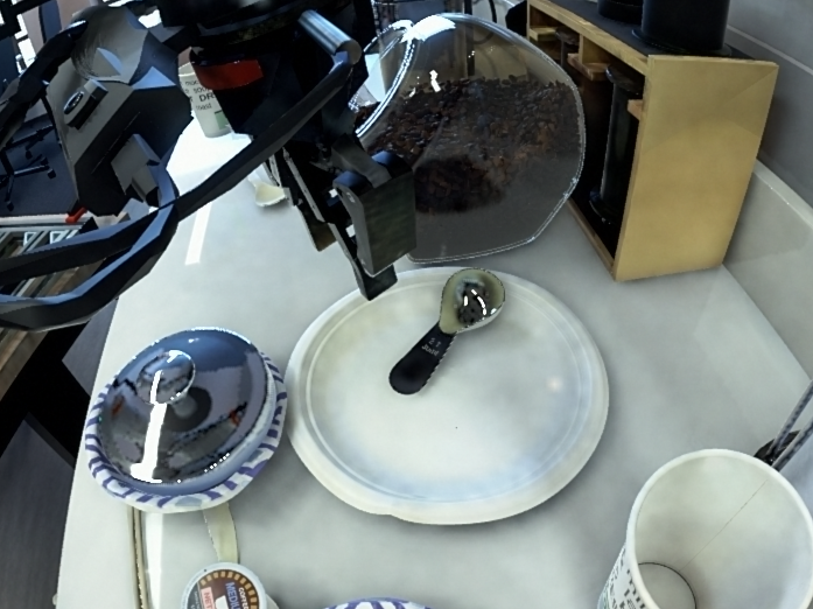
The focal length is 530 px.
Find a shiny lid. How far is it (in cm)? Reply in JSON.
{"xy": [205, 406], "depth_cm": 31.7}
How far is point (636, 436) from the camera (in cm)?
33.1
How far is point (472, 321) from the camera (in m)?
0.411
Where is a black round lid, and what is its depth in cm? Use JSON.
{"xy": [631, 12], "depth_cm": 36.1}
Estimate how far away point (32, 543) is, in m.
1.168
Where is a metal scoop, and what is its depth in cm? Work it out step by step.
Location: (464, 292)
Edges: (388, 381), (494, 275)
Apparent span = sqrt((494 - 388)^2 + (381 - 275)^2) = 150 px
Real span: about 11.7 cm
Depth = focal length * real span / apparent span = 530 * 11.7 / 150 = 41.3 cm
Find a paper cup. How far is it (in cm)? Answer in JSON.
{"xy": [752, 532], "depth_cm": 20.0}
